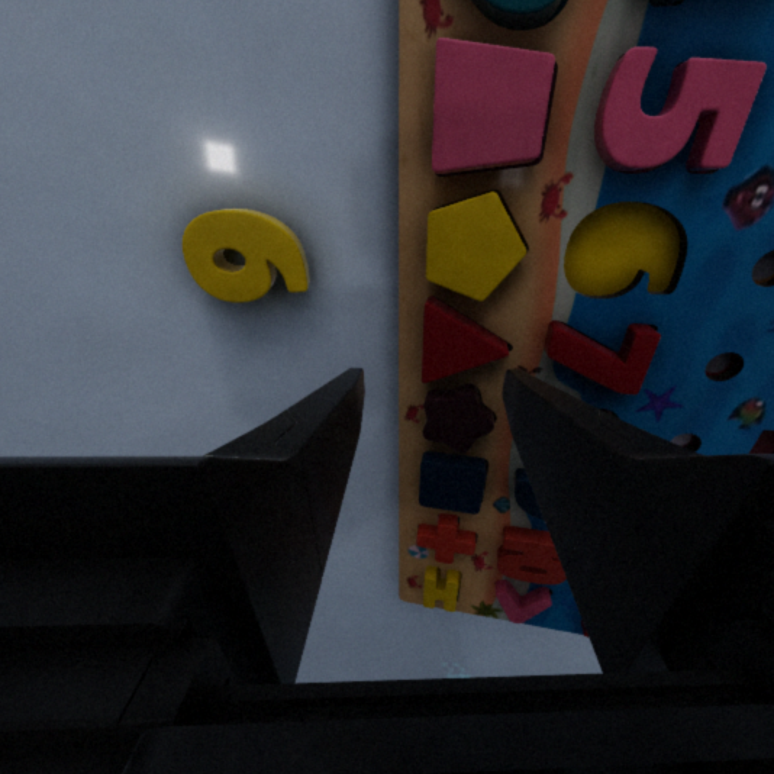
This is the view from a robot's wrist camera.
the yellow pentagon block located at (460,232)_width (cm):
3.2
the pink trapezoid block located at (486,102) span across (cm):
3.2
